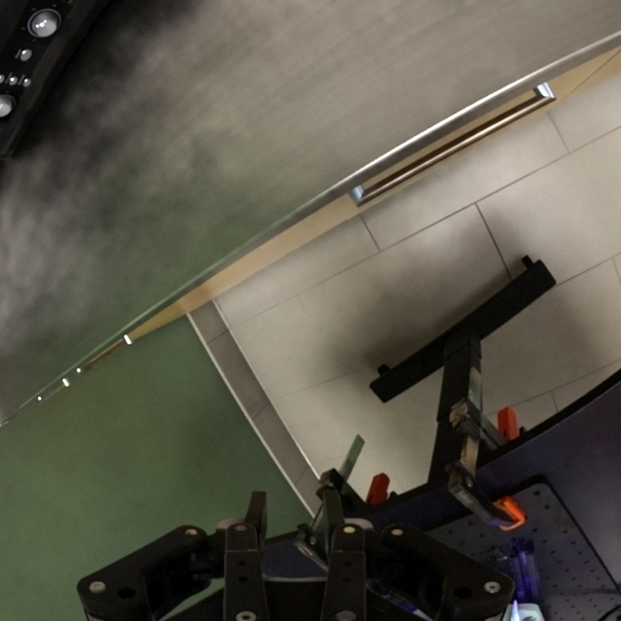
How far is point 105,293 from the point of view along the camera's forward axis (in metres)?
0.278

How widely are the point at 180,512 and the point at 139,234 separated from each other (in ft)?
3.006

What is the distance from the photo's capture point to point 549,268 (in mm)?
888

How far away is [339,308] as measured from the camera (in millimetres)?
1160

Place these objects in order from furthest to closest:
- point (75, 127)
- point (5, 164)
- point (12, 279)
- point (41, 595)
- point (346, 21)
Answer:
1. point (41, 595)
2. point (12, 279)
3. point (5, 164)
4. point (75, 127)
5. point (346, 21)

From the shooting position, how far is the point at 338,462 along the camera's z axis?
135.6 cm

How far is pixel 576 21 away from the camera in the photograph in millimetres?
110

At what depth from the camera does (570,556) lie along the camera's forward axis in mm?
291

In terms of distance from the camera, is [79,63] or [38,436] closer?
[79,63]

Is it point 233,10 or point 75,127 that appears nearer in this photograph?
point 233,10

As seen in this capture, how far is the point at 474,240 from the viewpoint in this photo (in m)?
0.948

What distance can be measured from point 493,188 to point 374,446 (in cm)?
91.9

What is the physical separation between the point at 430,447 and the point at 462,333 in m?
0.489

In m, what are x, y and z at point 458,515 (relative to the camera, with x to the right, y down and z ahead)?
(0.153, 0.211, 0.332)

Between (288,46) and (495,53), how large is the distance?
106 mm

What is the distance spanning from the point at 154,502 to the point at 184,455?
0.574 ft

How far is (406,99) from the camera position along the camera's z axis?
0.157m

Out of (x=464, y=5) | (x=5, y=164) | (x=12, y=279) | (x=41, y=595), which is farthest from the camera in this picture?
(x=41, y=595)

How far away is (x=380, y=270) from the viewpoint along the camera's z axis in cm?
107.4

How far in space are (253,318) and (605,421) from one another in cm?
113.5

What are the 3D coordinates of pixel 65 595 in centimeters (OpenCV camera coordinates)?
(-51.9, 63.3, 53.8)

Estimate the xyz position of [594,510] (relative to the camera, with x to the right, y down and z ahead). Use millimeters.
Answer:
(295, 210, 279)

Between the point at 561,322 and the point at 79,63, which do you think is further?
the point at 561,322
